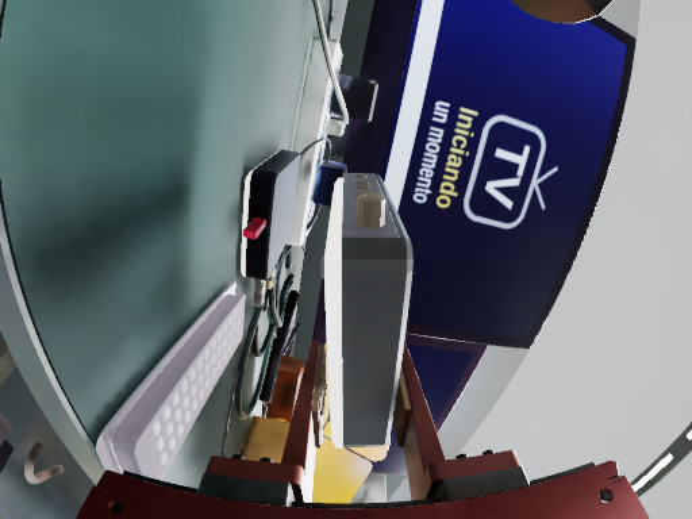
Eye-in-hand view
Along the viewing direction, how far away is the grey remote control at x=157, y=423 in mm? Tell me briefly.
123 mm.
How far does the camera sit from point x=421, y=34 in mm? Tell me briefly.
Depth: 421 mm.
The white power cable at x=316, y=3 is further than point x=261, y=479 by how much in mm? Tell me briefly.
It's 211 mm farther away.
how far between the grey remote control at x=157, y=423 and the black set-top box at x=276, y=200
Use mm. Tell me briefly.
roughly 198 mm
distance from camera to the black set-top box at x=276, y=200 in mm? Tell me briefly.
The depth is 275 mm.
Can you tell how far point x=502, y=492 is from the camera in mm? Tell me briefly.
61 mm or so.
